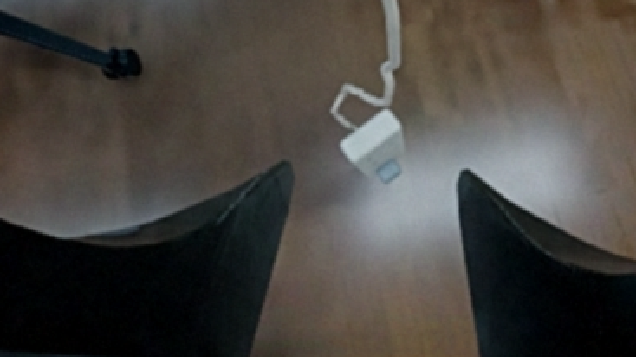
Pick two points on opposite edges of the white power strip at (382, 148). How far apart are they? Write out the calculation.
Physical size ≈ 6.8 cm
Opposite edges: (357, 167), (401, 134)
Apparent size = √((401 − 357)² + (167 − 134)²) = 55 px
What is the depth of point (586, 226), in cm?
72.7
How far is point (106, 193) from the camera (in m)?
0.74
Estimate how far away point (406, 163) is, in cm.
75.9
